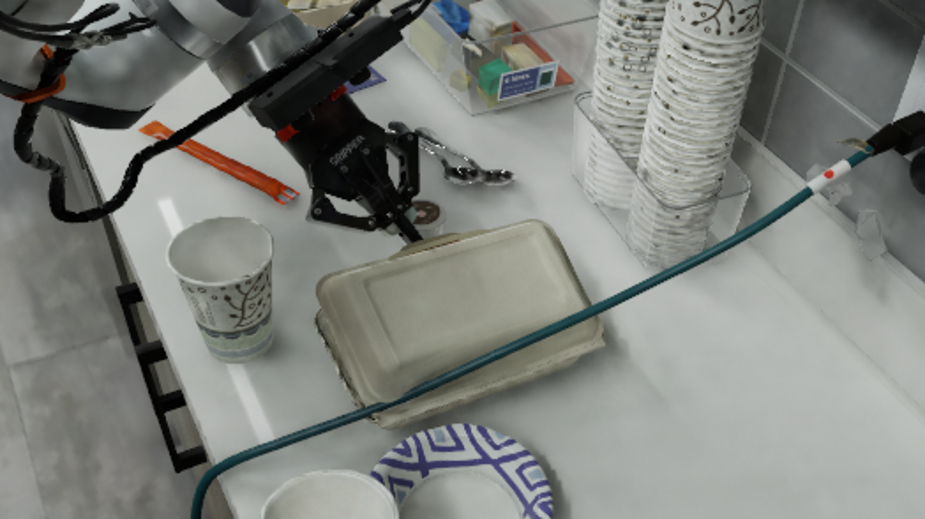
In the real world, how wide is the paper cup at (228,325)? Roughly 72 mm.
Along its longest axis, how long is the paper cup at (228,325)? Looks like 131 mm.
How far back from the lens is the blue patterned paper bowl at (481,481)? Depth: 823 mm.
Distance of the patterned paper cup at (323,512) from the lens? Around 704 mm.
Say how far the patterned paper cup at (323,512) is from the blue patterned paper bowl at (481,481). They're about 157 mm apart.
